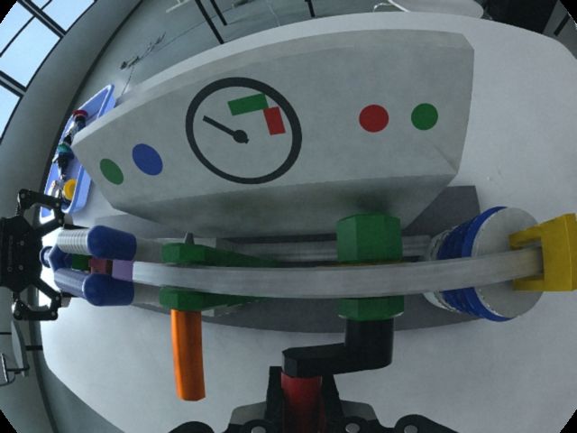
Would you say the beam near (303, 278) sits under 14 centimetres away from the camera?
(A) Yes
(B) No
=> A
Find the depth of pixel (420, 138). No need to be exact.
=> 6 centimetres
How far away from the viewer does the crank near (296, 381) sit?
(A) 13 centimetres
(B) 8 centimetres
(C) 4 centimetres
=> B
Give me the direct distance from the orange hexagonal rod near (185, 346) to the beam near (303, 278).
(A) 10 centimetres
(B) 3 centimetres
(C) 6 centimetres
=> C
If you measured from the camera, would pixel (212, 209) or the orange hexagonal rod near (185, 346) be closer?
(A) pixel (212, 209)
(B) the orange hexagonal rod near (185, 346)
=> B
